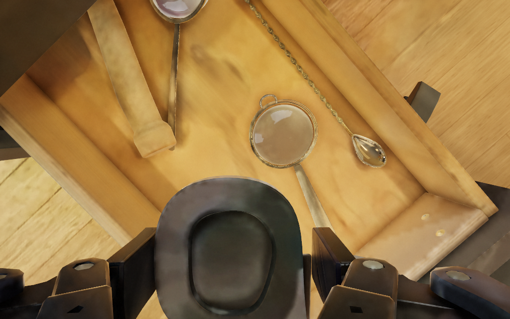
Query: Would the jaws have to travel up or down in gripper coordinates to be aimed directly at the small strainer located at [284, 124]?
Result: For pointing at the small strainer located at [284, 124], the required vertical shift in the gripper's frame is up.
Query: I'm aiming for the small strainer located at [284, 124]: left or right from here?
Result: To grasp the small strainer located at [284, 124], the jaws have to slide right.
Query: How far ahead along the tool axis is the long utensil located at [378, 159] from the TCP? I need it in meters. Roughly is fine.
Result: For the fingertips to be even with the long utensil located at [378, 159], the arm must advance 0.21 meters.
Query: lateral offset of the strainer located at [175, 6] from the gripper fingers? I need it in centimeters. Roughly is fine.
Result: The sideways correction needed to align the end effector with the strainer located at [175, 6] is 8 centimeters left.
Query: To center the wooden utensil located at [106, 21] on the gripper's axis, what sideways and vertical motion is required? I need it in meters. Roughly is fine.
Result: The sideways and vertical offset from the gripper's axis to the wooden utensil located at [106, 21] is 0.14 meters left and 0.16 meters up.
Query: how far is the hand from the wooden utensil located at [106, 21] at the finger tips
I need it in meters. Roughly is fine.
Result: The straight-line distance between the gripper tips and the wooden utensil located at [106, 21] is 0.28 meters.
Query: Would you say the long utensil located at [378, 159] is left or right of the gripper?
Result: From the hand's current position, the long utensil located at [378, 159] is to the right.
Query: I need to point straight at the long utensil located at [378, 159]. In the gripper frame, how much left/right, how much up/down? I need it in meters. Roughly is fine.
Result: To center the long utensil located at [378, 159] on the tool axis, the gripper moves 0.15 meters right and 0.02 meters up.
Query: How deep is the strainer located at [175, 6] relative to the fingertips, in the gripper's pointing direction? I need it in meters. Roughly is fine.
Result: Depth-wise, along the approach, the strainer located at [175, 6] lies in front of the fingers by 0.21 meters.
